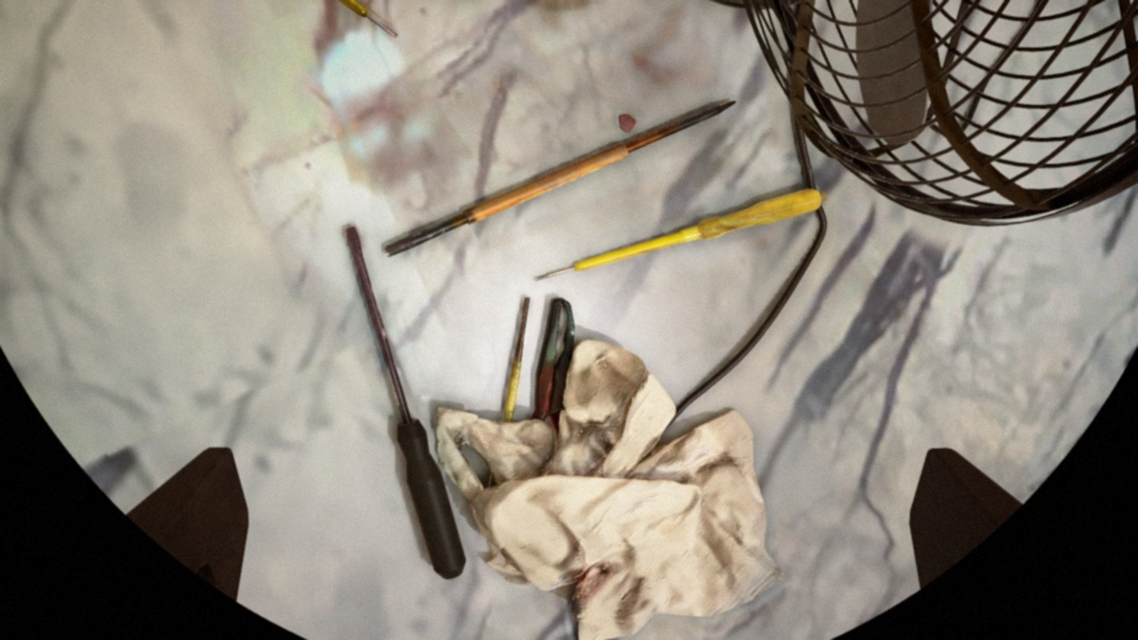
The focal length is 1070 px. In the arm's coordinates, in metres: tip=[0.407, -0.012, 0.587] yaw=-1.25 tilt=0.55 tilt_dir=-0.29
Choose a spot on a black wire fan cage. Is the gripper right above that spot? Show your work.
Black wire fan cage: at (803, 118)
Going straight down, the gripper lands at: (269, 160)
Error right in the picture ≈ 0.248 m
Error up in the picture ≈ 0.032 m
Picture right, in the arm's axes = (cos(yaw), sin(yaw)) = (cos(-1.25), sin(-1.25)) = (0.315, -0.949)
Picture up, in the arm's axes = (-sin(yaw), cos(yaw)) = (0.949, 0.315)
Move = error right × picture right + error up × picture up = 0.248 × (0.315, -0.949) + 0.032 × (0.949, 0.315) = (0.108, -0.225) m
Target = tip + move = (0.407, -0.012) + (0.108, -0.225) = (0.515, -0.237) m
Distance to move = √(0.108² + (-0.225)²) = 0.250 m
Lined up (within 0.02 m)? 0.250 ≥ 0.02, so no
